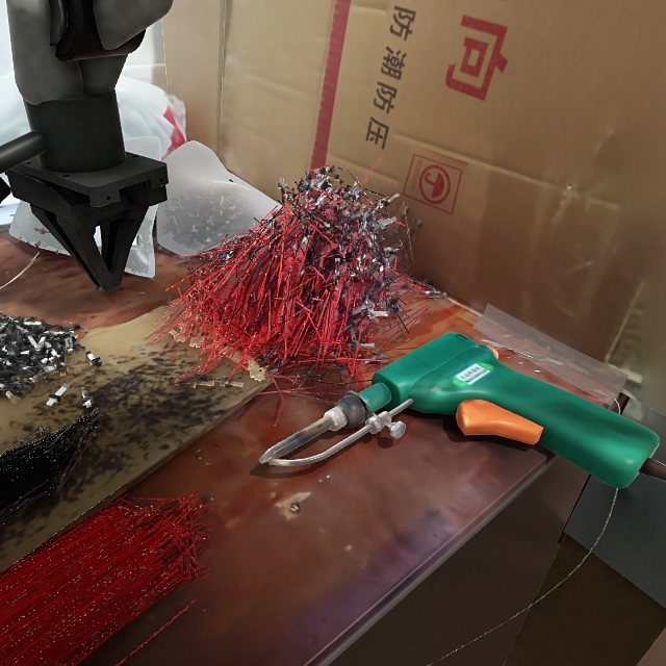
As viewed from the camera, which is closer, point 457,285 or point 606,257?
point 606,257

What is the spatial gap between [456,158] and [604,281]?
0.514ft

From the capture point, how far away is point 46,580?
0.844ft

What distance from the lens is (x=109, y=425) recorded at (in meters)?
0.351

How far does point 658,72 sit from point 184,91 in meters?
0.614

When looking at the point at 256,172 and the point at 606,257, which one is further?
the point at 256,172

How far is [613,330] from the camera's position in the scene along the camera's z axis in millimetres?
398

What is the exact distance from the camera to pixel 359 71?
1.704ft

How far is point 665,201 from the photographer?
1.162 ft

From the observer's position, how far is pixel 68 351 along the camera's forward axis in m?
0.405

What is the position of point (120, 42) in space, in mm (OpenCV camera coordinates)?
(-122, -167, 318)

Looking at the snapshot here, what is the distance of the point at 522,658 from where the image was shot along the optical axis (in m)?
0.610

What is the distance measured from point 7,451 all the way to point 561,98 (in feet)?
1.400

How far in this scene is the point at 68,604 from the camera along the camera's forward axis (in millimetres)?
250

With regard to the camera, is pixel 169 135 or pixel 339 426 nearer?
pixel 339 426

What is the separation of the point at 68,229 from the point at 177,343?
11.0cm

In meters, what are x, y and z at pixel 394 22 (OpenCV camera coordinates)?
(0.053, -0.267, 0.477)

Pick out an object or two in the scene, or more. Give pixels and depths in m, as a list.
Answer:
- green soldering gun (453,381): 0.369 m
